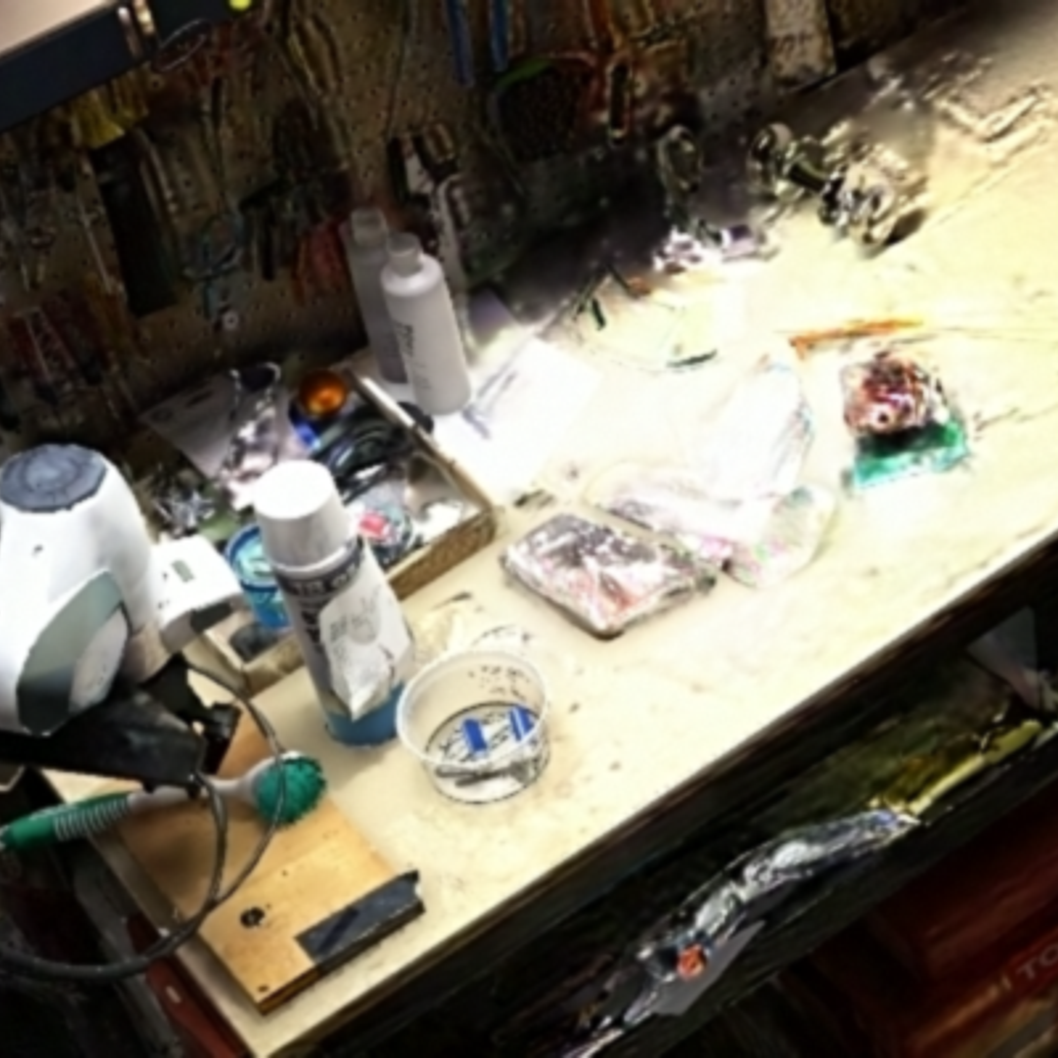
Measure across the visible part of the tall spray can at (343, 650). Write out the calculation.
True size ≈ 8.3 cm
Endpoints: (306, 664), (409, 628)
Size in the image = √((409 − 306)² + (664 − 628)²) = 109 px
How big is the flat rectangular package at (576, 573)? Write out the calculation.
True size ≈ 14.9 cm
Endpoints: (505, 550), (674, 606)
Size in the image = √((674 − 505)² + (606 − 550)²) = 178 px
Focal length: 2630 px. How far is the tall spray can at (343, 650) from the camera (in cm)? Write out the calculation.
Depth = focal length × true size ÷ size in the image = 2630 × 8.3 ÷ 109 = 200.3 cm
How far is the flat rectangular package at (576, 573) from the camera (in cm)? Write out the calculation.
Depth = focal length × true size ÷ size in the image = 2630 × 14.9 ÷ 178 = 220.2 cm
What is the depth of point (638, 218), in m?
2.425
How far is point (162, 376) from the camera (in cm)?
225.3
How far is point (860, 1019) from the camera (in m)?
2.550
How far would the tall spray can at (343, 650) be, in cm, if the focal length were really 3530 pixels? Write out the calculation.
Depth = focal length × true size ÷ size in the image = 3530 × 8.3 ÷ 109 = 268.8 cm
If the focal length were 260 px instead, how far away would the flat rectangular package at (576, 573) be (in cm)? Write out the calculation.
Depth = focal length × true size ÷ size in the image = 260 × 14.9 ÷ 178 = 21.8 cm
